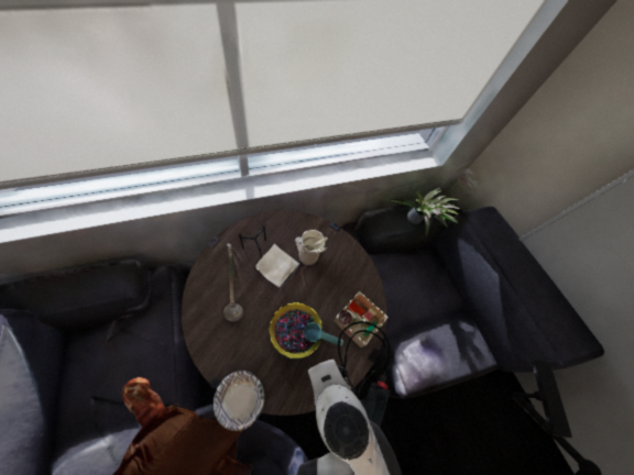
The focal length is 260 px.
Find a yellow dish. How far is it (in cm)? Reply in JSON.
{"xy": [279, 312], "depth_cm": 88.7}
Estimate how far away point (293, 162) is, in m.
1.546
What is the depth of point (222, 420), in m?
0.750
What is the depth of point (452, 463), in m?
1.587
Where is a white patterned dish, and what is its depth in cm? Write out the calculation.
Location: (243, 397)
Edges: (213, 400), (263, 400)
Size in pixels = 263 − 213 = 50 px
Real size ≈ 14.9 cm
Distance = focal length × real size / size in pixels = 260 × 14.9 / 50 = 77.5 cm
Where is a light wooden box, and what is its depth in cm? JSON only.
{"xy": [378, 317], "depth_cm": 96.0}
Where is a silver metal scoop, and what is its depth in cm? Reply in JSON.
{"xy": [236, 309], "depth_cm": 89.3}
